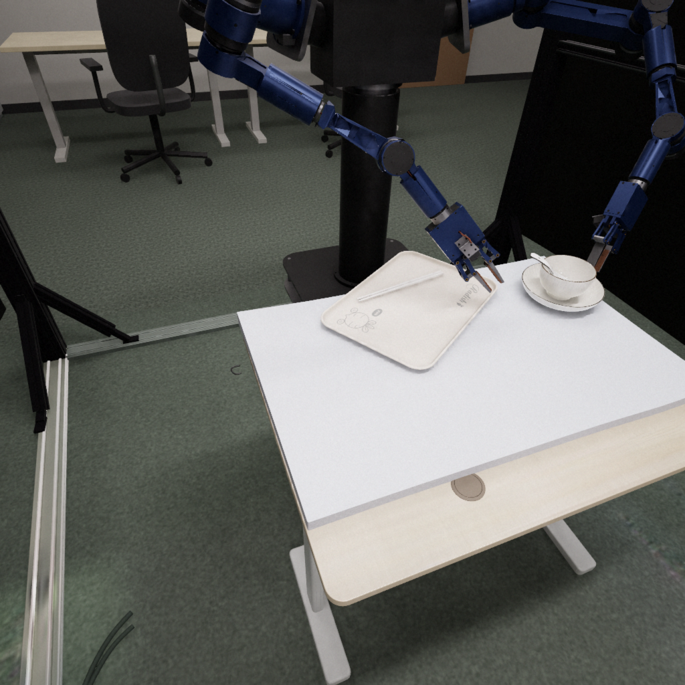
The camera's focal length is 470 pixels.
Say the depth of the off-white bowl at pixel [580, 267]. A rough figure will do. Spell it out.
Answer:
one hundred six centimetres
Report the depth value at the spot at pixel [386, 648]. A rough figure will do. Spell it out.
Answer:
one hundred twelve centimetres
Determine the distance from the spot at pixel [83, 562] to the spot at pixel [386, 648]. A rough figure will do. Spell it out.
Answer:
eighty-two centimetres
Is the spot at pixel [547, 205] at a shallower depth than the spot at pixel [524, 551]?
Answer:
no
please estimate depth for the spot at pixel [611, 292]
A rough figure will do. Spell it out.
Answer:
two hundred thirty centimetres
